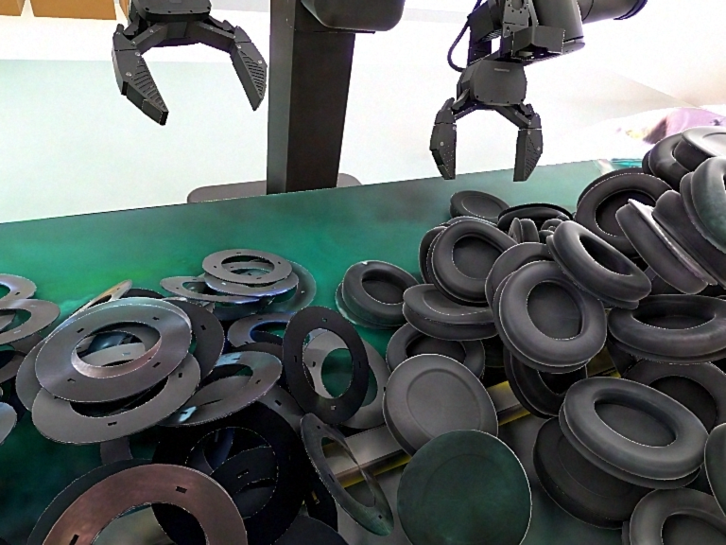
Compare the depth of the black ear cushion at pixel 570,249 and the flat ring at pixel 122,369. Which is farther?
the black ear cushion

How far back from the lens is the spot at 419,297, in inches?
18.0 in

Give me the range from the camera to the spot at 697,354. Use inches.
13.5 in

Compute the depth of the spot at 274,443 in camera coordinates. Use inches.
12.5 in

does the camera sit more than 65 in from the spot at 324,89
no

Quick one: depth of the spot at 452,278, in inches?
17.7 in

